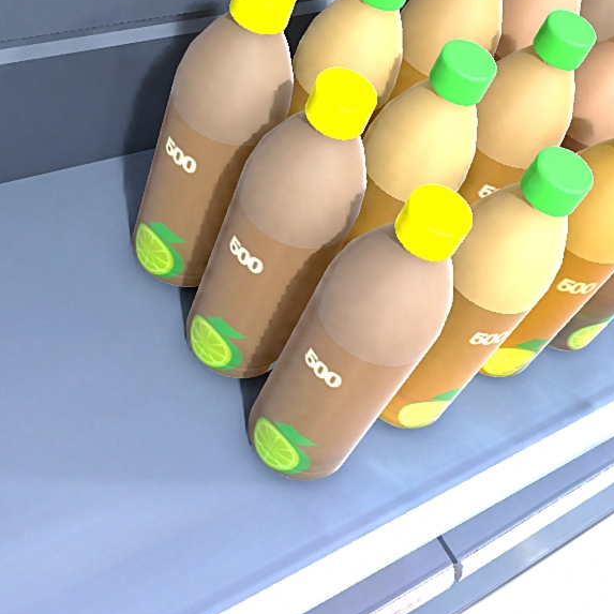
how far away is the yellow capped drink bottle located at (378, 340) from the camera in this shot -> Approx. 45.1 cm
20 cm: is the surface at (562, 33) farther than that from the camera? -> Yes
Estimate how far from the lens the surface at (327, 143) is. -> Approx. 45.6 cm
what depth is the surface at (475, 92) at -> Approx. 48.9 cm
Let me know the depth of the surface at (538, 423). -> Approx. 64.9 cm
